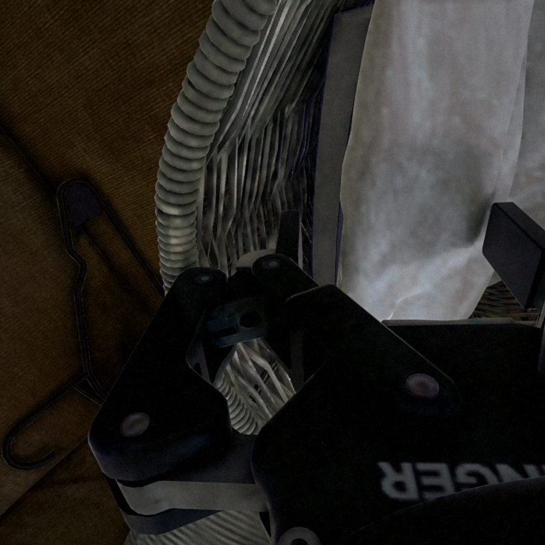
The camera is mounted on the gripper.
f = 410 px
<question>Which direction, left or right, aligns the end effector with the clothes hanger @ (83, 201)?</question>
<answer>Left.</answer>
<question>fingertips—pixel (54, 334) distance, in centimetres?</question>
<answer>40.4 centimetres.</answer>
<question>For alignment with pixel (309, 159), what lateral step should the arm take, in centimetres?</question>
<answer>Left by 3.1 centimetres.</answer>
